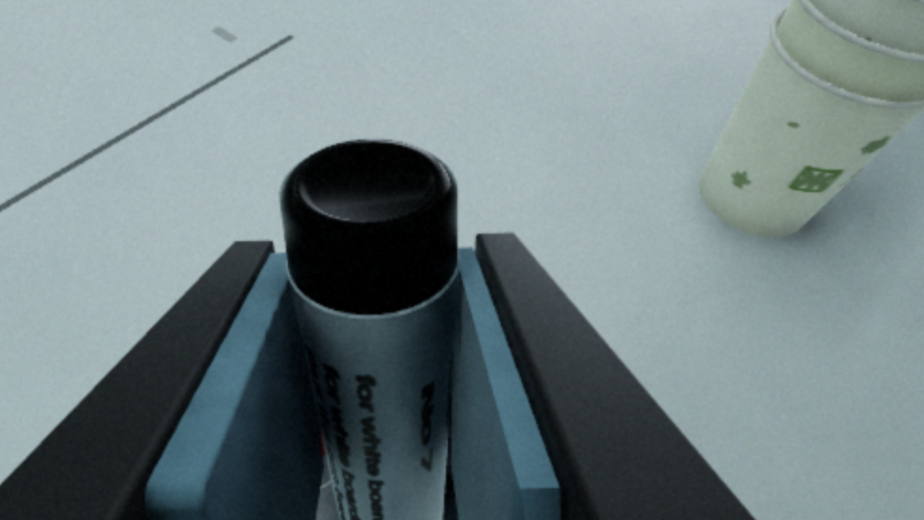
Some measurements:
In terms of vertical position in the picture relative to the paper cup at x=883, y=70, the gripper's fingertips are further down.
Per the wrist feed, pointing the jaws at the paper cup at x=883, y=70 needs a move up.
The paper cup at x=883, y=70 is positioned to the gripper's right.
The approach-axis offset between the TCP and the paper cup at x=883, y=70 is 20 cm.
